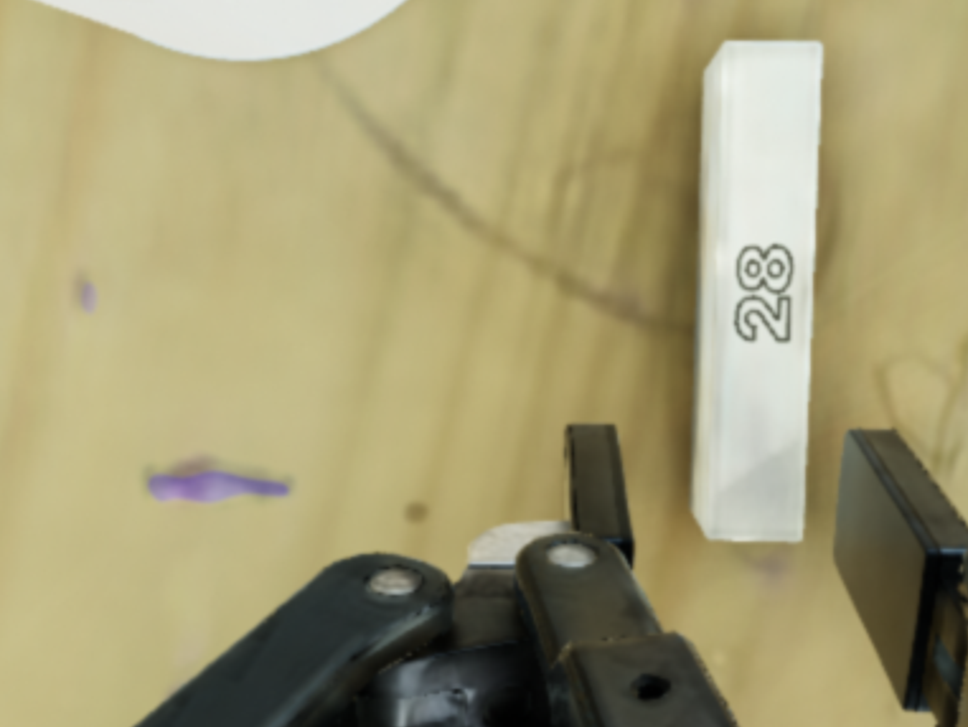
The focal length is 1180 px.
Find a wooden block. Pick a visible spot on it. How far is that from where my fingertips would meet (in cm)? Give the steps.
Where the fingertips would meet: at (723, 489), depth ≈ 17.0 cm
Wooden block: at (750, 438), depth ≈ 17.9 cm
Ahead = object depth - fingertip depth = 17.9 - 17.0 = 0.9 cm
Right of the fingertips ≈ 0.6 cm
Down from the fingertips ≈ -0.7 cm
Total distance = √(ahead² + right² + down²) = √(0.9² + 0.6² + (-0.7)²) = 1.3 cm
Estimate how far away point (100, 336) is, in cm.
20.7
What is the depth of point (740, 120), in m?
0.18
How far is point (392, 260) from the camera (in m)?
0.20
